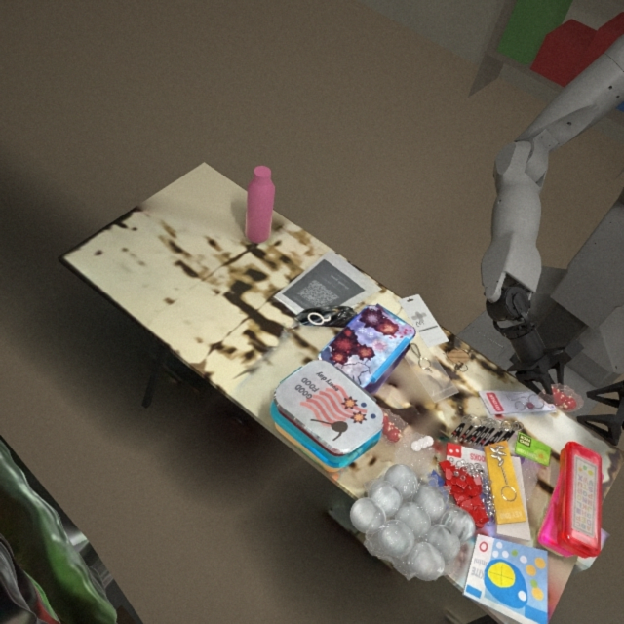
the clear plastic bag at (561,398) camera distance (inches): 44
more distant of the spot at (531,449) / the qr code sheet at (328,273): qr code sheet at (328,273)
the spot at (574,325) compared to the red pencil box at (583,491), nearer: red pencil box at (583,491)
